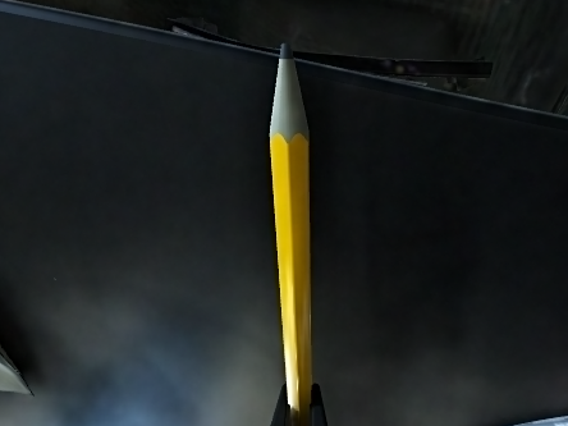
Work out whether the yellow pencil @ (287, 104) or the point at (274, 285) is the more distant one. Tell me briefly.
The point at (274, 285), I'd say.

Distance, the point at (298, 397) to the yellow pencil @ (287, 104)? Tell me briefly.
roughly 78 mm

What distance is the point at (316, 218) from the camera at? Tell me briefly.
Close to 78 mm.

Given the point at (42, 73) and the point at (399, 418), return the one farther from the camera. Tell me briefly.
The point at (399, 418), by depth.

How far from the camera would you say the point at (298, 397) is? Tell me briefly.
88 mm from the camera.

Distance from camera to the point at (328, 104): does it exceed 100 mm? (Y/N)
N.

Depth reading at the point at (535, 232)? Tell me briefly.
Somewhere near 67 mm.

